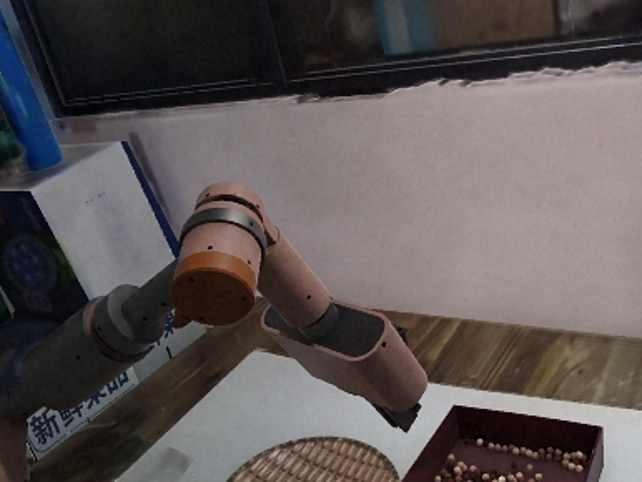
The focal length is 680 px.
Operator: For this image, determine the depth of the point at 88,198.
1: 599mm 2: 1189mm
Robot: 2
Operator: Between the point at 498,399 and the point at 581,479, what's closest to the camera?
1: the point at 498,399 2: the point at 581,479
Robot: 2
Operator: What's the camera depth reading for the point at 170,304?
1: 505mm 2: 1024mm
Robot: 1
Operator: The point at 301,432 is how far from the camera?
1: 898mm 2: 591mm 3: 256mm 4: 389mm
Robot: 1
